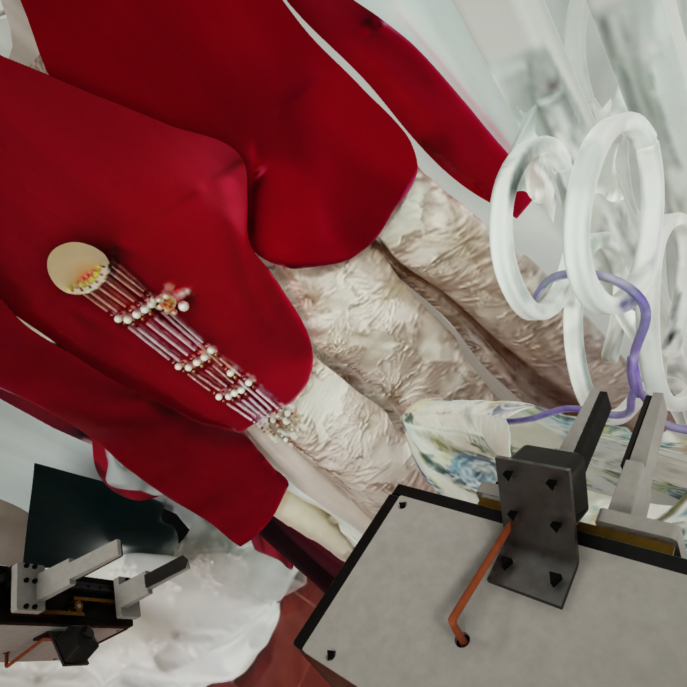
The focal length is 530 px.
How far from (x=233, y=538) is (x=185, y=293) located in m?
0.38

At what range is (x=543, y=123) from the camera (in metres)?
0.28

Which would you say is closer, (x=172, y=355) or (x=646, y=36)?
(x=646, y=36)

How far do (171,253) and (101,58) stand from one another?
160 millimetres

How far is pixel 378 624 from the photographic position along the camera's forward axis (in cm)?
20.1

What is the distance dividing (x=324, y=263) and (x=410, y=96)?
212mm

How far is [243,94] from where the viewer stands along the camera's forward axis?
1.582 ft

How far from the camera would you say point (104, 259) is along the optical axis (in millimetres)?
456

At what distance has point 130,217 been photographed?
1.511ft

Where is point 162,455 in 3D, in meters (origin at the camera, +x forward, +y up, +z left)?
(0.597, -0.126, 0.202)

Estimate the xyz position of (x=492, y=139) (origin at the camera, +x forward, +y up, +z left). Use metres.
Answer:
(0.619, 0.237, -0.172)

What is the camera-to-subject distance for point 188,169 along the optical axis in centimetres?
45.3

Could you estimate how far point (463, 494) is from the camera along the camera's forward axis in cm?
48.1

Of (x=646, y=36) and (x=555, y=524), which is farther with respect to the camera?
(x=646, y=36)

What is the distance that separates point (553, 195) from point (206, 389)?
0.39 meters

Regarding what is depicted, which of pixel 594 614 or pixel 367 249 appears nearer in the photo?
pixel 594 614

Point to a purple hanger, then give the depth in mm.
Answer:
(638, 388), 277 mm

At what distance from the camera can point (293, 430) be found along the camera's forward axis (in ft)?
1.98
